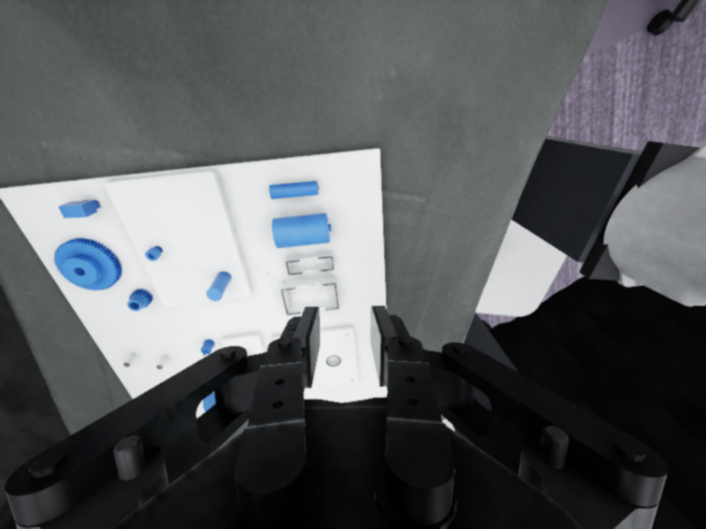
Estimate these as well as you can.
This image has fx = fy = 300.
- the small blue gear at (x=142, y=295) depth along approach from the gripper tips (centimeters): 21
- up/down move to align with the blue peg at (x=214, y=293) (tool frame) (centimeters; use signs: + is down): 4
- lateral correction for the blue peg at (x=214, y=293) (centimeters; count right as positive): -14
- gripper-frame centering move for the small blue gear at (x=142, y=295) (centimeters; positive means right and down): -24, 5
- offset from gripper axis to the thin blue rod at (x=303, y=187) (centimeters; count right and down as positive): -4, -7
